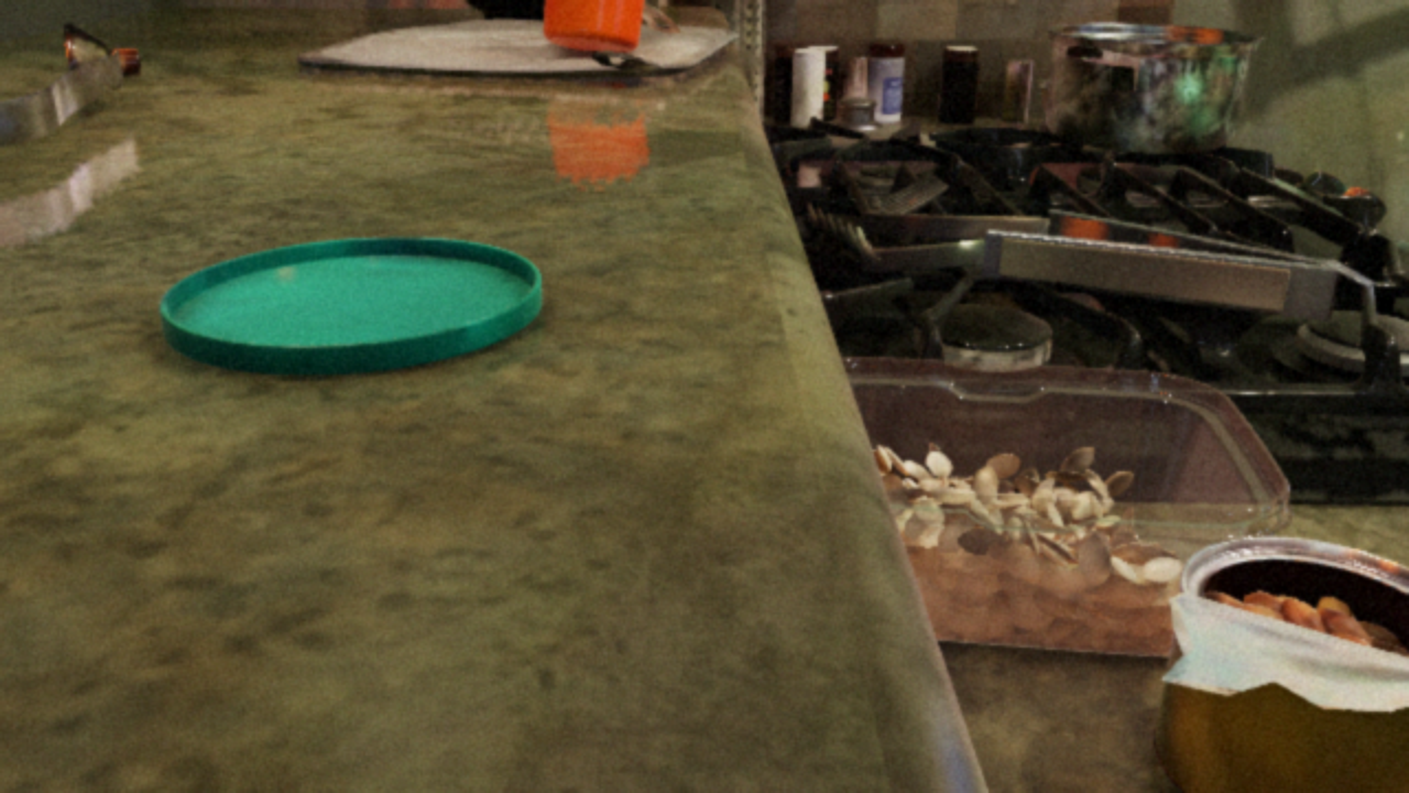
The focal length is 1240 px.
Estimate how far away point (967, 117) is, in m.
1.540
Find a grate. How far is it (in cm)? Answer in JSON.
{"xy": [1110, 201], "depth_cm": 102.0}
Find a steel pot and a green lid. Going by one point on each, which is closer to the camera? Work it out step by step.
Steel pot: pixel (1152, 82), depth ≈ 103.7 cm
Green lid: pixel (353, 320), depth ≈ 28.2 cm
Depths: 28.2 < 103.7
Closer to the camera: green lid
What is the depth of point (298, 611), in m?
0.172
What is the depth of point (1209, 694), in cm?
37.4
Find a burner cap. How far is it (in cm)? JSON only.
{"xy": [985, 320], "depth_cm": 72.1}
